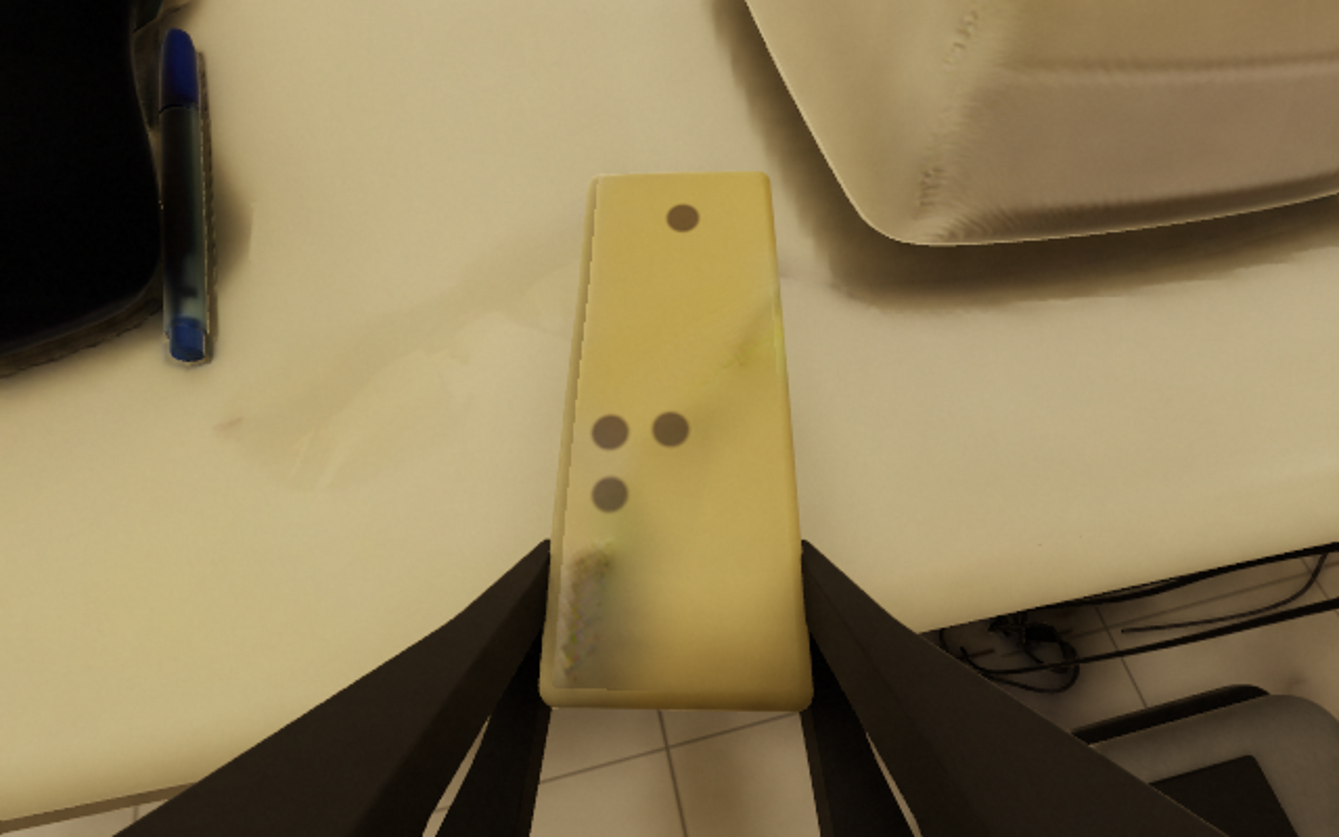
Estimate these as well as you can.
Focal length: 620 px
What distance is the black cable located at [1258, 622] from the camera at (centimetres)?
I'd say 46.3 cm.
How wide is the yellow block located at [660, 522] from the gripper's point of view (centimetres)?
The yellow block located at [660, 522]: about 4.2 cm.
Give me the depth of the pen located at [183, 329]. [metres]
Roughly 0.181 m.
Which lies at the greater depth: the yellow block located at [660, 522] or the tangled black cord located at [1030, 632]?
The tangled black cord, I'd say.
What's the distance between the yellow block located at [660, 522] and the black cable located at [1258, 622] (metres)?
0.584 m
